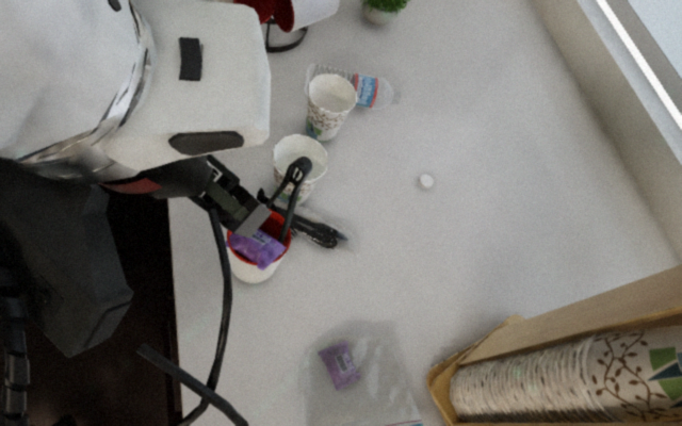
If I'm looking through this camera, how far away is the mug rack at (282, 48)? -> 88.9 cm
camera distance: the spot at (65, 342) less than the wrapped black cutlery at (310, 230)? Yes or no? -> yes
distance the wrapped black cutlery at (310, 230) and the purple packet at (252, 249) -> 15.8 cm
